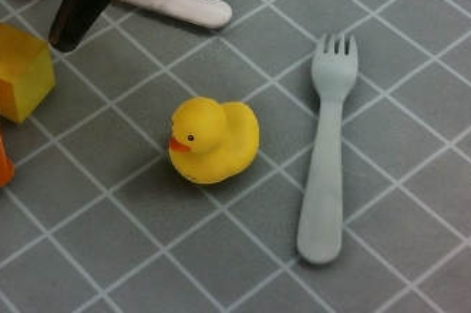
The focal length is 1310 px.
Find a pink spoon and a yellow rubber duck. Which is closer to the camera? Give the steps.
Pink spoon: at (189, 10), depth ≈ 76.3 cm
Yellow rubber duck: at (211, 133), depth ≈ 66.0 cm
Compare the depths: 66.0 < 76.3
Closer: yellow rubber duck
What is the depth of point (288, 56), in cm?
74.0
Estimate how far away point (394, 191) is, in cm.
67.1
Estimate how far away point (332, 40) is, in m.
0.736
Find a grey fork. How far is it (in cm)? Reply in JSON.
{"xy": [327, 201], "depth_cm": 66.3}
